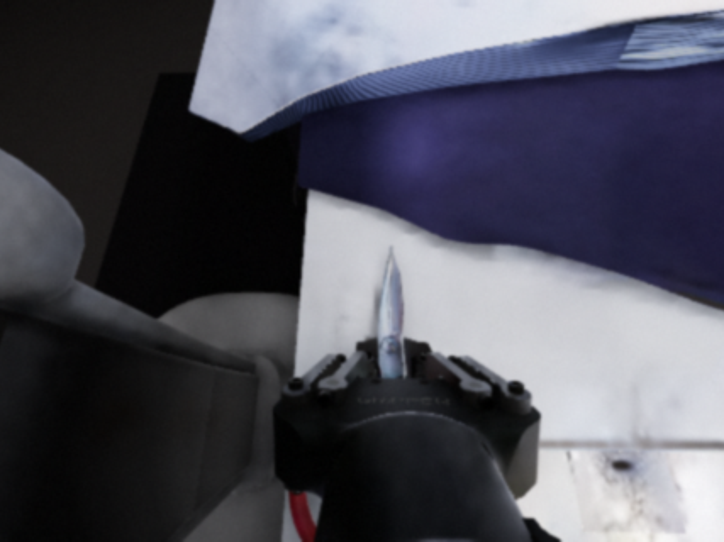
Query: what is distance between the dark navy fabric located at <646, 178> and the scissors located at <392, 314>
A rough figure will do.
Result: 25 cm
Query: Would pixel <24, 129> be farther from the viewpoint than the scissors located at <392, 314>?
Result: yes
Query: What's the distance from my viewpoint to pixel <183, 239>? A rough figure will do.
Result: 113 cm
